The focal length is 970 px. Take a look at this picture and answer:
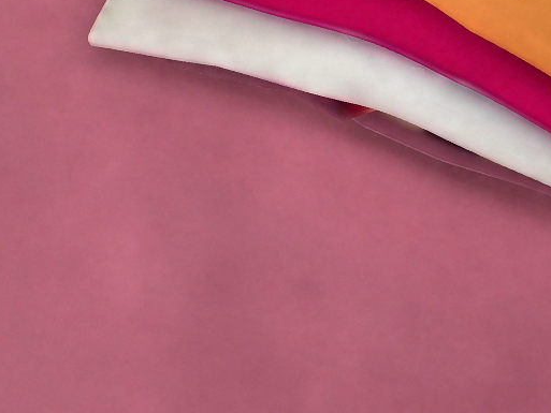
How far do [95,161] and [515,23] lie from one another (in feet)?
0.44

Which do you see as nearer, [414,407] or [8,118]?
[414,407]

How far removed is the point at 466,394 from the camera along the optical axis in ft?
0.92

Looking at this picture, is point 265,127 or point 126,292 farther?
point 265,127

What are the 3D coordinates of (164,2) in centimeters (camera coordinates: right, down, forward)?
(-3.4, -6.3, 29.8)

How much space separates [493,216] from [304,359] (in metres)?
0.08

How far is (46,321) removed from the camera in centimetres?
27.6

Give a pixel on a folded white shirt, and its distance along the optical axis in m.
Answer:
(193, 31), 0.294 m

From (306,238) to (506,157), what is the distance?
6.5 centimetres

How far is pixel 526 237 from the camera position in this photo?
305 millimetres

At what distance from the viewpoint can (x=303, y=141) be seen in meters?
0.31

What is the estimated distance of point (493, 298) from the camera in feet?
0.97

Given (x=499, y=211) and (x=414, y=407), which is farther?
(x=499, y=211)

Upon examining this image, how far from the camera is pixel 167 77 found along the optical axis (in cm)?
31.7

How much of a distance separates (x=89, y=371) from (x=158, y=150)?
74mm

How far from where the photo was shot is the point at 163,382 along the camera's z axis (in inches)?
10.72

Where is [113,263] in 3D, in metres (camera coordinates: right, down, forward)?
(-0.048, 0.017, 0.286)

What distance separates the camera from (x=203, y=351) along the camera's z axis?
27.8 centimetres
